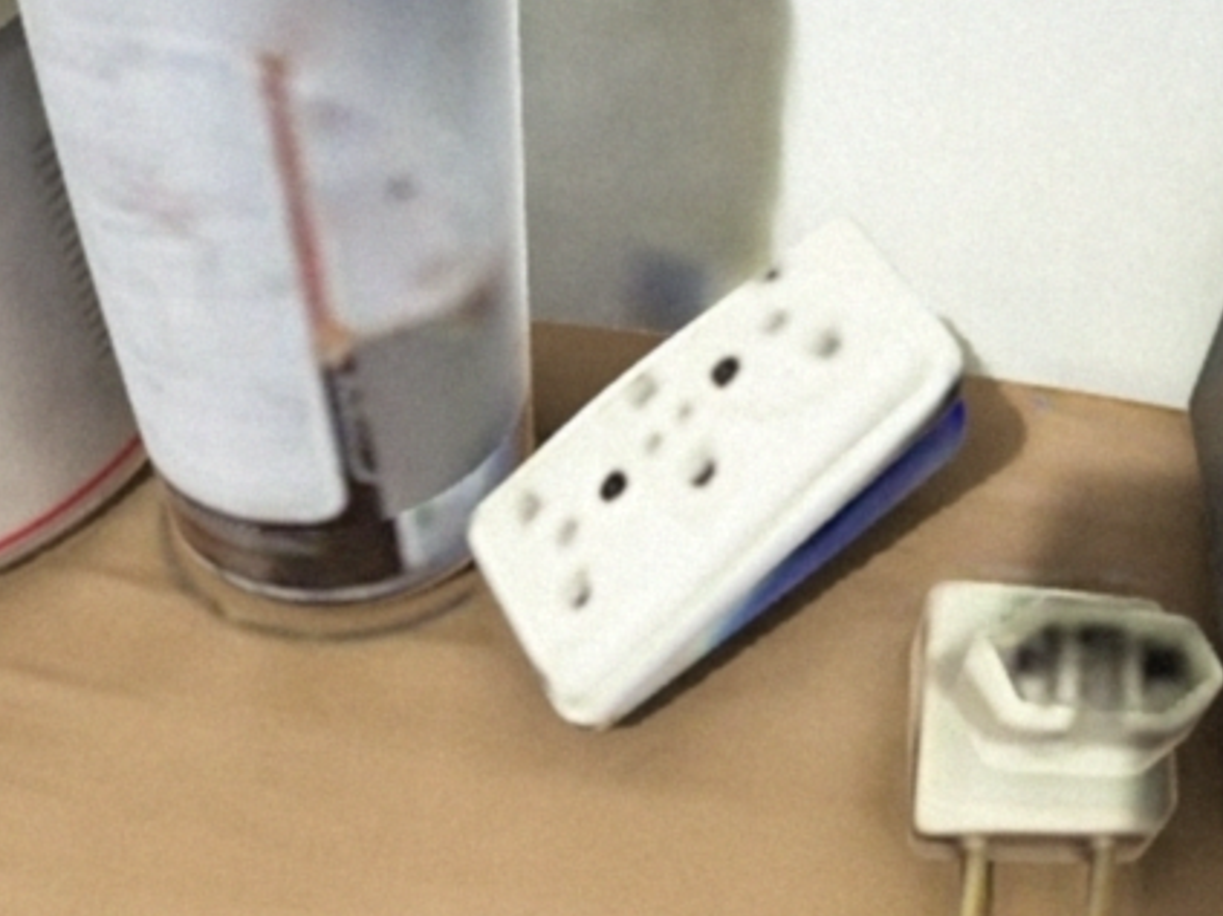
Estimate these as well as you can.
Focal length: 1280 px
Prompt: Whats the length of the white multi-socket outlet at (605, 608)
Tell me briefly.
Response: Looks like 0.074m.

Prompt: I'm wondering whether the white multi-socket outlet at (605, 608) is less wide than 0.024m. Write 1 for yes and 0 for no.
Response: 0

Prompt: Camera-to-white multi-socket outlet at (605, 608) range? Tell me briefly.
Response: It's about 0.176m away.

